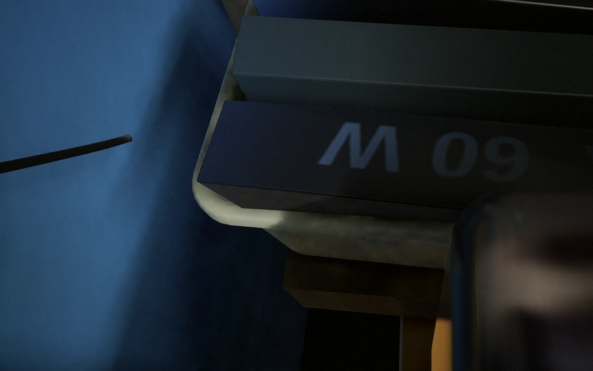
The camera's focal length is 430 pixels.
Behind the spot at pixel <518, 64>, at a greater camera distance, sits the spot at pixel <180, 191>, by 41.1 centimeters.
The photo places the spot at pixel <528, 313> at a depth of 8.9 centimeters.
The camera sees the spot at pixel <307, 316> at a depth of 126.6 centimeters.
